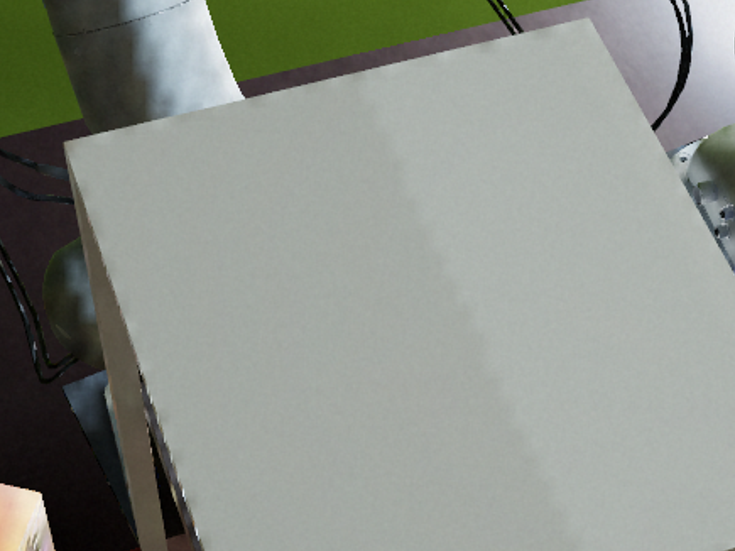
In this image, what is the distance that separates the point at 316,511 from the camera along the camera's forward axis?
30.12 inches

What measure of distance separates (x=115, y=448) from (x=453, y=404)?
0.902 meters

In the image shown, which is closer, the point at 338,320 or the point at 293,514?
the point at 293,514

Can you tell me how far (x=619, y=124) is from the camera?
35.35 inches

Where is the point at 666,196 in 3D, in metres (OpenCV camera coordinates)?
(0.148, -0.039, 0.871)

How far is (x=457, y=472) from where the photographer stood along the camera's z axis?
77.7 centimetres

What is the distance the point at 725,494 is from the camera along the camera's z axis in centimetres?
77.3

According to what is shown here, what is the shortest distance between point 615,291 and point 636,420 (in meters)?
0.071

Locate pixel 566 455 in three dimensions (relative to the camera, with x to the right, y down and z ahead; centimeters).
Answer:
(8.8, 8.0, 78.3)

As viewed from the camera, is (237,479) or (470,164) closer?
(237,479)

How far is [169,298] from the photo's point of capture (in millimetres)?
829

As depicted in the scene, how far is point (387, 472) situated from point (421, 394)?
43 millimetres

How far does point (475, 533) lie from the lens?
76.0cm

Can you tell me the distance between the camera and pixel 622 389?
2.639 feet

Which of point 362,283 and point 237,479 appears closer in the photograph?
point 237,479

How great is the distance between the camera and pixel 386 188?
870 mm

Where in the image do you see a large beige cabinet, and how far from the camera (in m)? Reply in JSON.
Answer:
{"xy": [543, 479], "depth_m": 0.776}

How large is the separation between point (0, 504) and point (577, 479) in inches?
19.75
